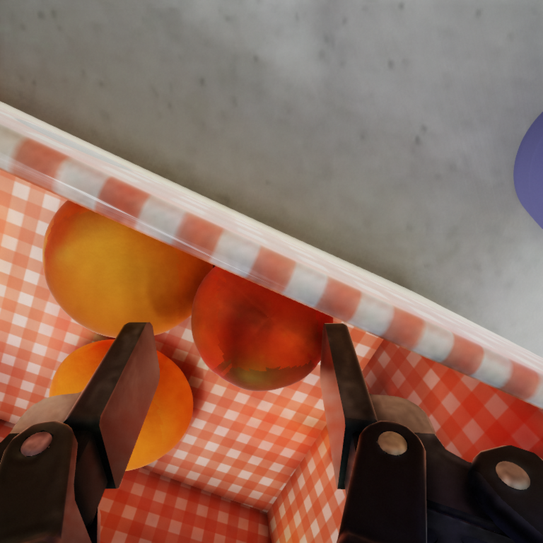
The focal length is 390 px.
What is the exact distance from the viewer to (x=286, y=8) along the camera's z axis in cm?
12.3

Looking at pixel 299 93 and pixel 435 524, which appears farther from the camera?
pixel 299 93

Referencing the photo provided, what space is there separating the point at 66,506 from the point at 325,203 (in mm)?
118

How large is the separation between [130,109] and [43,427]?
0.351 feet

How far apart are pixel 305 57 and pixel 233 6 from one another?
2.7 cm

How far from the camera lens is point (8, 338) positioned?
16.0 cm

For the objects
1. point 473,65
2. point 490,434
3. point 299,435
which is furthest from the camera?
point 299,435

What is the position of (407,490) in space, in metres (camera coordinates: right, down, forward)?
(0.021, 0.034, 0.061)

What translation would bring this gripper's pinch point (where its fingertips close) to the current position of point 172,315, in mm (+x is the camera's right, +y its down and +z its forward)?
(-22, -6, 10)

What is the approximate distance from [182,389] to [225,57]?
0.400ft

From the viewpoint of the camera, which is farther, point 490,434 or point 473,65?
point 473,65

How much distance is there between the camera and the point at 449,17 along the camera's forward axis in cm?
12.3

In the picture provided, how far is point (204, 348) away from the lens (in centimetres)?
11.5

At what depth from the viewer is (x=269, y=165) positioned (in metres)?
0.142

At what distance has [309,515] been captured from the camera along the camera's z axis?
165 millimetres

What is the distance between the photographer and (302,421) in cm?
17.3

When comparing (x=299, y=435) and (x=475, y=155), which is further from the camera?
(x=299, y=435)

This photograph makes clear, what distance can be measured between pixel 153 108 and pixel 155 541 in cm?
17.4

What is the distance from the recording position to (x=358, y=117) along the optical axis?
0.442 feet

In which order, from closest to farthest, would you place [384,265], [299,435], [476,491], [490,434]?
1. [476,491]
2. [490,434]
3. [384,265]
4. [299,435]

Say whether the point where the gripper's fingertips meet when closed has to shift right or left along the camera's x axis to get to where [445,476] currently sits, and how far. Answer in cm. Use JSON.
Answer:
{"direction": "right", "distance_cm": 4.1}

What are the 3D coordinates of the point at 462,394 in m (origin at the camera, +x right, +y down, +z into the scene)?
(0.058, 0.038, 0.119)

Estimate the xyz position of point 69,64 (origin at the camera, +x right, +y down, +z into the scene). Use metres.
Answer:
(-0.068, -0.070, 0.131)

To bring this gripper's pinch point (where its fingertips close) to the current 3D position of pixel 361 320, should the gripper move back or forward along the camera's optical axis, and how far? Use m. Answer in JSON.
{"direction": "back", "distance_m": 0.063}

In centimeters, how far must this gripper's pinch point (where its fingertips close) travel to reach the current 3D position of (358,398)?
4.5

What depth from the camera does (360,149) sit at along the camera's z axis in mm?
139

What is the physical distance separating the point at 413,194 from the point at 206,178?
7.8cm
